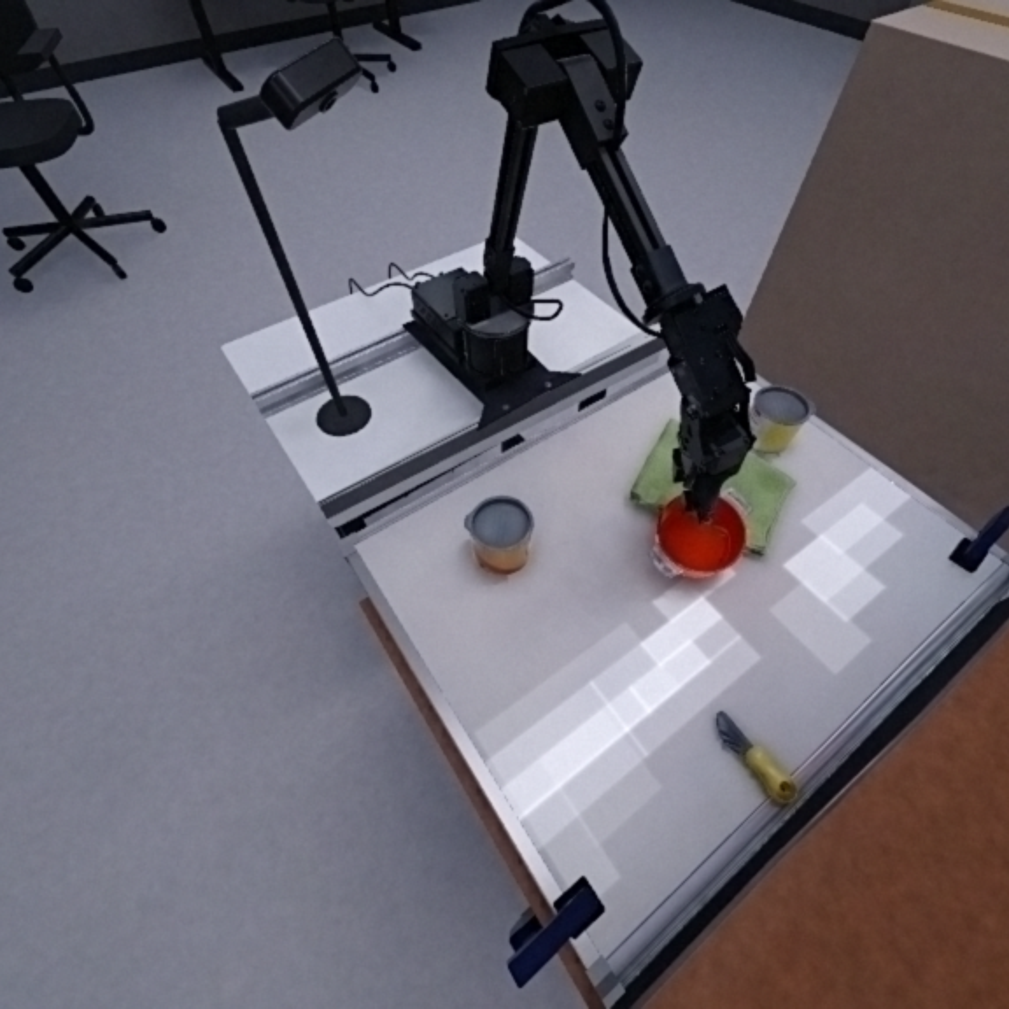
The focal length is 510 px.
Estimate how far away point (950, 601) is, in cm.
53.9
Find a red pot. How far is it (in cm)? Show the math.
Location: (680, 547)
Edges: (655, 540), (745, 528)
Apparent size = √((745 − 655)² + (540 − 528)²) = 91 px
True size ≈ 9.3 cm
Distance = focal length × true size ÷ apparent size = 510 × 9.3 ÷ 91 = 52.1 cm
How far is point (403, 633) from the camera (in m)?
0.522
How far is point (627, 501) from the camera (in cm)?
61.1
